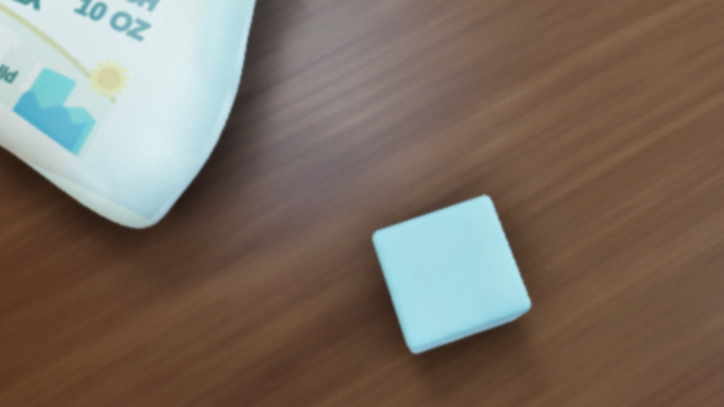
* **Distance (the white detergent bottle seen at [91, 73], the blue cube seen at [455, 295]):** 8.1 centimetres.
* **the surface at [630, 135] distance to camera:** 15.1 centimetres.
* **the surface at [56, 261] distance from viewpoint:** 15.7 centimetres.
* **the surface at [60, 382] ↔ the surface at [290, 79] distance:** 8.4 centimetres.
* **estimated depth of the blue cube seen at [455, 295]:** 12.3 centimetres.
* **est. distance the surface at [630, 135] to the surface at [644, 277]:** 3.3 centimetres.
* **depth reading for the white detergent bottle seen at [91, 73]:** 13.3 centimetres.
